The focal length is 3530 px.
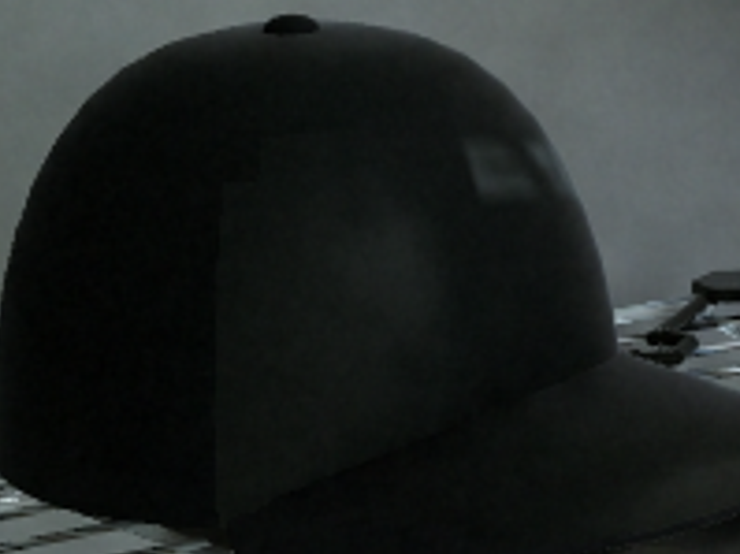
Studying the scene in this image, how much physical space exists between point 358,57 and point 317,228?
6.0 centimetres

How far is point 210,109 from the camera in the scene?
3.052 feet

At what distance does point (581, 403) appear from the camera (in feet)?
3.03

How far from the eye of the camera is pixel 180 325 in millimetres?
913

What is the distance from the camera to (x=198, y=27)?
143.2 cm

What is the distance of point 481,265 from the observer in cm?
92.2

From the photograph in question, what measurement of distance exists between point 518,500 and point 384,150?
0.10m

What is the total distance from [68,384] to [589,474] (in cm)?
14.2

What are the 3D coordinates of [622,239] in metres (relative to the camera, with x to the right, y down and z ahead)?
(0.111, -0.016, 1.541)

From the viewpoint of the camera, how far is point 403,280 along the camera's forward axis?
91.2 cm

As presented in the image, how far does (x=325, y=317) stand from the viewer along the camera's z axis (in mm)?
907

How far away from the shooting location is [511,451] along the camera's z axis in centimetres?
90.3

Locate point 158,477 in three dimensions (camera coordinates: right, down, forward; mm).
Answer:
(-55, 52, 918)

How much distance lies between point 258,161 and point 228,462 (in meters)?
0.08

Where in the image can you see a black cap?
[329,187]
